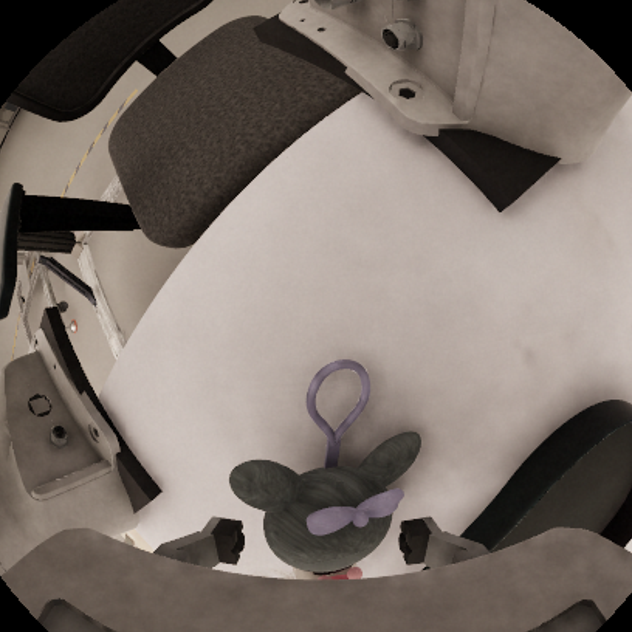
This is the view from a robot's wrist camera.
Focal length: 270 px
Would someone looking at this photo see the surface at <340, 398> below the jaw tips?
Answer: no
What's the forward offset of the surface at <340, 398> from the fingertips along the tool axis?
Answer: 0.8 in
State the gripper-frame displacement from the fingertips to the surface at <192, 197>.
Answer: left: 7.7 in, up: 12.9 in and forward: 8.4 in
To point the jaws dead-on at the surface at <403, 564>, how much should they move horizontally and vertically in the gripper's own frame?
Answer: right: 2.2 in and down: 2.3 in
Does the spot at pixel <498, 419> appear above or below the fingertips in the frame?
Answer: above
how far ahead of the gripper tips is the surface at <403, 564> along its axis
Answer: 1.4 in
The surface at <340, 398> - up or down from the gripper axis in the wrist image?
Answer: up
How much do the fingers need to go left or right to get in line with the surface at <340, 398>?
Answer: right: 0.4 in
